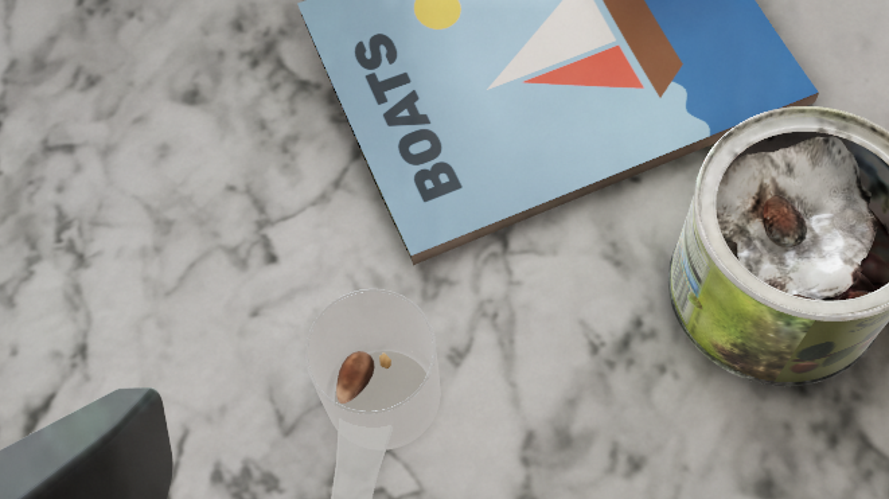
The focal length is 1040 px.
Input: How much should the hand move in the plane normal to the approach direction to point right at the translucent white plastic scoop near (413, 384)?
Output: The alignment correction needed for the translucent white plastic scoop near (413, 384) in the gripper frame is 0.031 metres to the left and 0.139 metres down.
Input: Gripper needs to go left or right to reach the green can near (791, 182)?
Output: The green can near (791, 182)? right.
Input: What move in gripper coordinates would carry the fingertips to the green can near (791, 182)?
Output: The TCP reaches the green can near (791, 182) after a tool-frame translation of 0.110 metres to the right, 0.062 metres down and 0.283 metres forward.
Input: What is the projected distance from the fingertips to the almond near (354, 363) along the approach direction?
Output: 0.264 metres along the approach axis.
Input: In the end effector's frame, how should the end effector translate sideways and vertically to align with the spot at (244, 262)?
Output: To line the gripper up with the spot at (244, 262) in its own frame, it should move 0.103 metres to the left and 0.106 metres down.
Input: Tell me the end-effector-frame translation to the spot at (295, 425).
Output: Looks like 0.077 metres to the left, 0.152 metres down and 0.254 metres forward.
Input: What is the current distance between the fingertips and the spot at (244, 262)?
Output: 0.342 metres from the fingertips.
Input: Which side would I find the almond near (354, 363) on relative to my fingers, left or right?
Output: It's left for the almond near (354, 363).
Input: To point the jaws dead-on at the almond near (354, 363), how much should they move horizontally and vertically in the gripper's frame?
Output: The alignment correction needed for the almond near (354, 363) in the end effector's frame is 0.054 metres to the left and 0.130 metres down.
